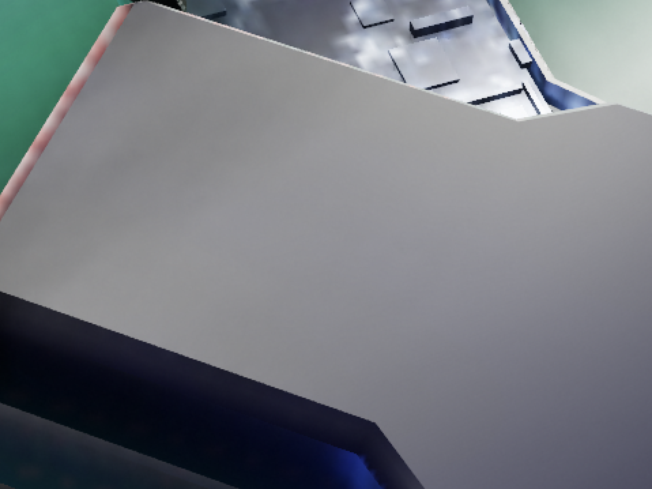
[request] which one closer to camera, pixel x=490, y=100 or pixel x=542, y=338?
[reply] Pixel x=542, y=338.
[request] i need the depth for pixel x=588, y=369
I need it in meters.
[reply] About 0.446 m.
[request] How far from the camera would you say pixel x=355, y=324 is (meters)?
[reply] About 0.449 m.
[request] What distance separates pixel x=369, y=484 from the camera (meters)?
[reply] About 0.437 m.
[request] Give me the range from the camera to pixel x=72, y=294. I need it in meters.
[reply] About 0.450 m.
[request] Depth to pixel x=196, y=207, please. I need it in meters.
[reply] About 0.463 m.
